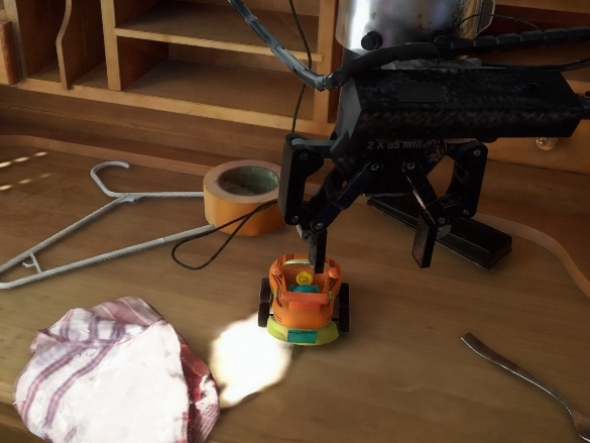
- distance from the orange toy car @ (308, 320) to pixel (361, 42): 38.9 cm
- the orange toy car @ (308, 320)/the white clothes hanger @ (25, 254) farther from lens: The white clothes hanger
- camera depth of the black keyboard cable @ (243, 222): 87.8 cm
- 3D distance between pixel (511, 72) and the white clothes hanger @ (25, 254): 67.1 cm
- closer: pixel (374, 44) or pixel (95, 172): Pixel (374, 44)
- distance camera to pixel (511, 72): 45.3 cm
- est. distance the black keyboard cable @ (243, 222) to pixel (460, 44): 46.7 cm
